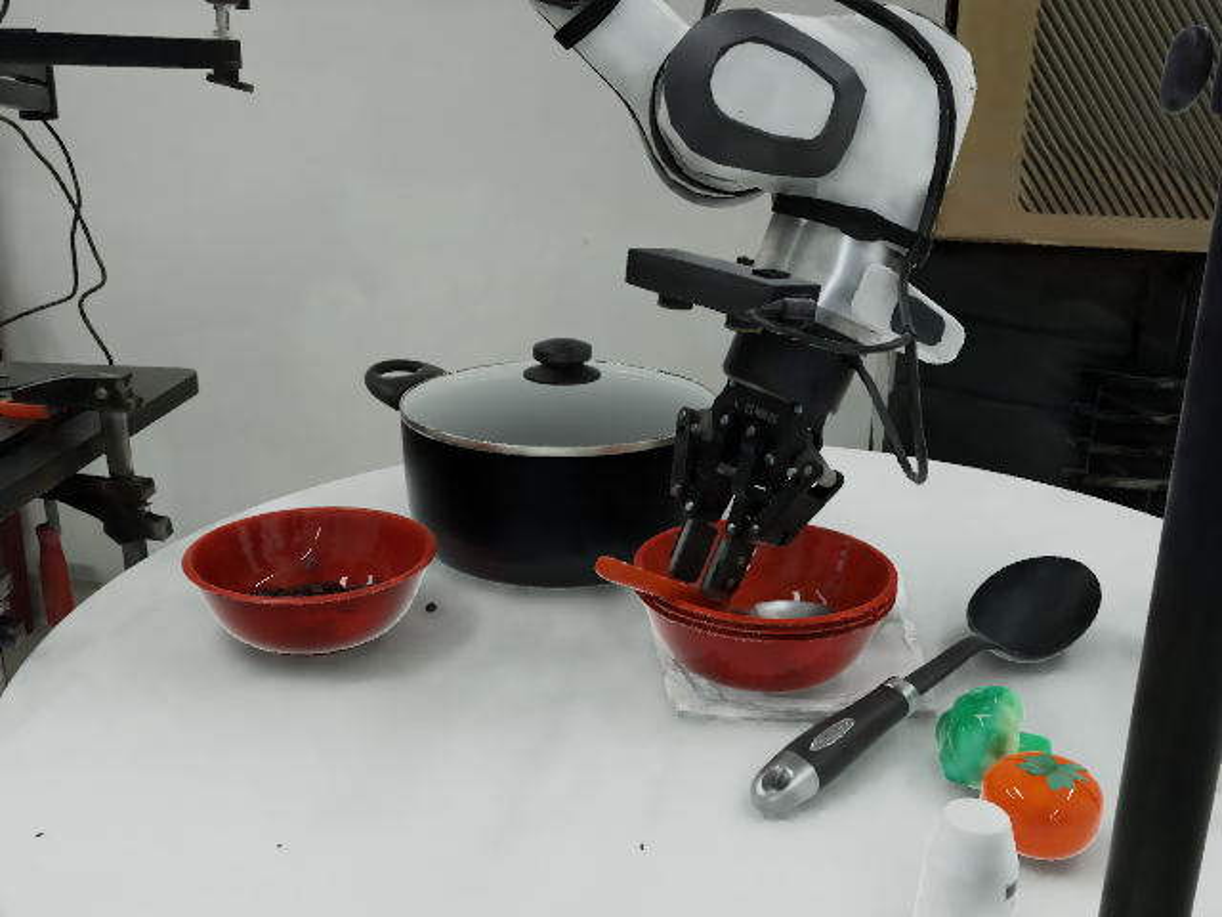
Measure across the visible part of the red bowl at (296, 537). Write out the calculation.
Physical size ≈ 14.2 cm
Opposite edges: (190, 580), (421, 580)
Size in pixels = 421 - 190 = 231 px
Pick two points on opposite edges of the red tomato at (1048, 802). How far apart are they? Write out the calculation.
Physical size ≈ 5.5 cm
Opposite edges: (1014, 753), (1081, 851)
Size in pixels = sqrt((1081 - 1014)^2 + (851 - 753)^2) = 119 px
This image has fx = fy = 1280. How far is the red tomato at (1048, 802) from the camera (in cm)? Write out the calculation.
Depth = focal length * physical size / size in pixels = 1280 * 5.5 / 119 = 59.2 cm
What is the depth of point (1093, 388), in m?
1.293
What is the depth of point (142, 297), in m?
2.266
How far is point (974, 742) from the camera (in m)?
0.666
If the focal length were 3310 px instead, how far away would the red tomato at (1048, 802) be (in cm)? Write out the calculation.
Depth = focal length * physical size / size in pixels = 3310 * 5.5 / 119 = 153.0 cm
